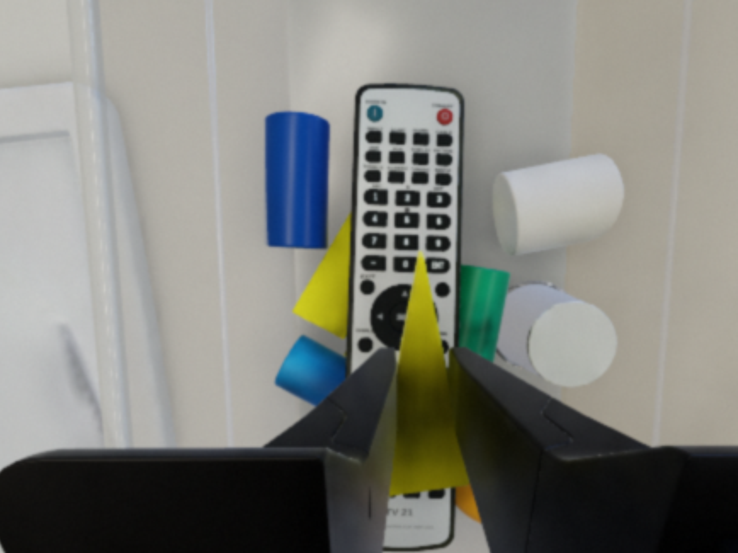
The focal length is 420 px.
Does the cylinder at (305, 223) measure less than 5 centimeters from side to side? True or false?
true

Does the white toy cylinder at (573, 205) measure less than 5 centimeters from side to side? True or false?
true

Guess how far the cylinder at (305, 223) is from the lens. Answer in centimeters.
around 19.3 centimeters

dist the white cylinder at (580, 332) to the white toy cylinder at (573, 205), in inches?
around 2.1 inches

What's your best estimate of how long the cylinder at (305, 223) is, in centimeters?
around 5.9 centimeters

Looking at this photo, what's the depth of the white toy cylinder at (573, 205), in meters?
around 0.179 meters

